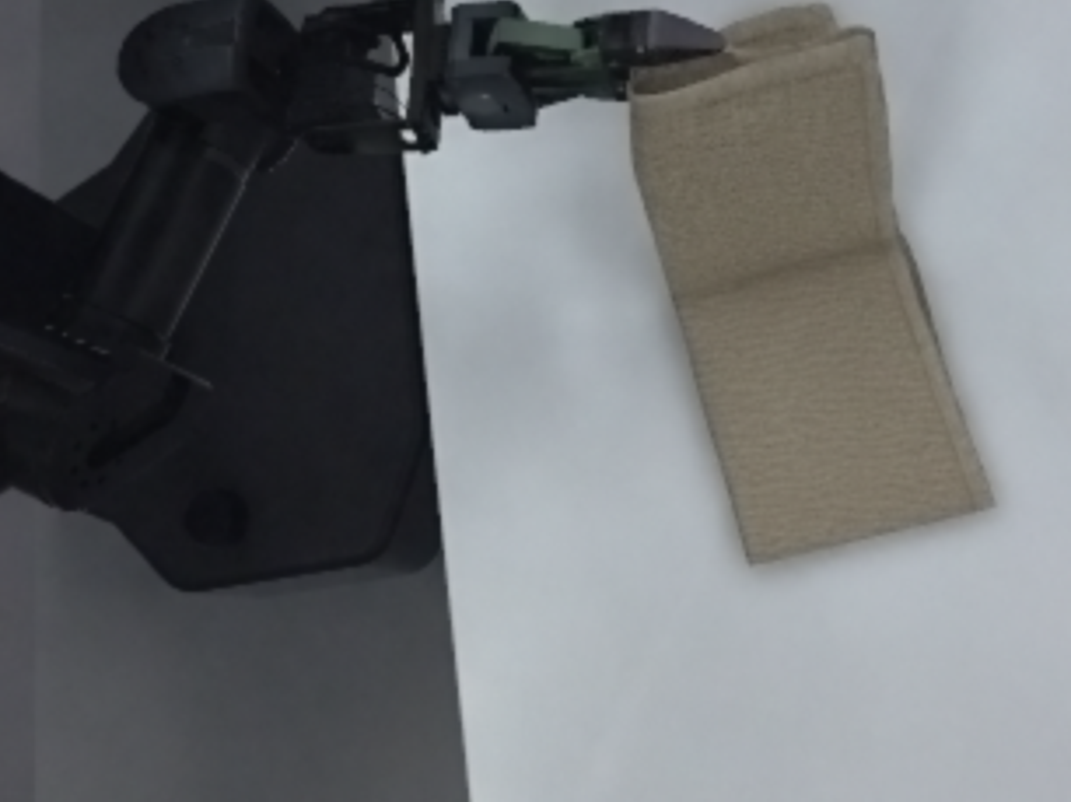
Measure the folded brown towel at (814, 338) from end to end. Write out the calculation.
Physical size: about 39.0 cm
Edge pixels: (733, 25), (866, 538)
Apparent size = sqrt((866 - 733)^2 + (538 - 25)^2) = 530 px
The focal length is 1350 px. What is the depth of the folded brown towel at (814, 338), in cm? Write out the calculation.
Distance from the camera = focal length * physical size / apparent size = 1350 * 39.0 / 530 = 99.3 cm
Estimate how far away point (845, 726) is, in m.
0.897
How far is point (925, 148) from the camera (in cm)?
100.0
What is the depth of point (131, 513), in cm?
155.1
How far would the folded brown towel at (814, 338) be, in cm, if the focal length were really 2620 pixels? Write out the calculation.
Distance from the camera = focal length * physical size / apparent size = 2620 * 39.0 / 530 = 192.8 cm
